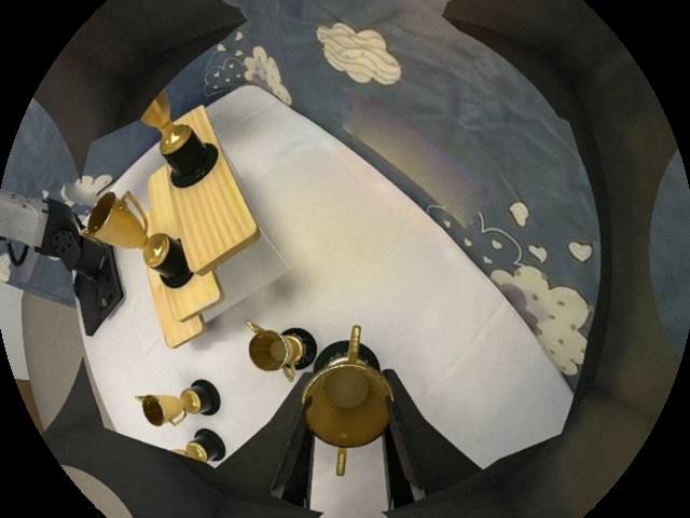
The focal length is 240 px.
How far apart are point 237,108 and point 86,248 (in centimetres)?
39.6

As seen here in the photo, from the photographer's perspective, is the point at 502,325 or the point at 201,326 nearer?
the point at 201,326

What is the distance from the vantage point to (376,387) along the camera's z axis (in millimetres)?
92

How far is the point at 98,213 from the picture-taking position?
0.10 metres

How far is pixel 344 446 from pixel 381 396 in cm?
2.6

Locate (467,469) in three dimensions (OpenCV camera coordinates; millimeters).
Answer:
(28, 49, 36)

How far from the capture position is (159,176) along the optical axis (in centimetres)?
22.3

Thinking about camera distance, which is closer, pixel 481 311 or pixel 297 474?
pixel 297 474

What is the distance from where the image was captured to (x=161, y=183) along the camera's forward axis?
0.22m

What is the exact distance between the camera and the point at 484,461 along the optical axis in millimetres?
191

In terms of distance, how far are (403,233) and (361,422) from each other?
245mm

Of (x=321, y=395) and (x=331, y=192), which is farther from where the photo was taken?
(x=331, y=192)

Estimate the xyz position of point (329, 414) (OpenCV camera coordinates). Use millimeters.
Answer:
(-7, 66, 88)

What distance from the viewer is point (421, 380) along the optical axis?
236 millimetres

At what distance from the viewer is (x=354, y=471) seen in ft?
0.66

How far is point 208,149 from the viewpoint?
16.3 centimetres

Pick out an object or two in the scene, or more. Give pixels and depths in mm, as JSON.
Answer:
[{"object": "gold trophy", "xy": [361, 400], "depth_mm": 101}]

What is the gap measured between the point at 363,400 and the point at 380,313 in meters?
0.17
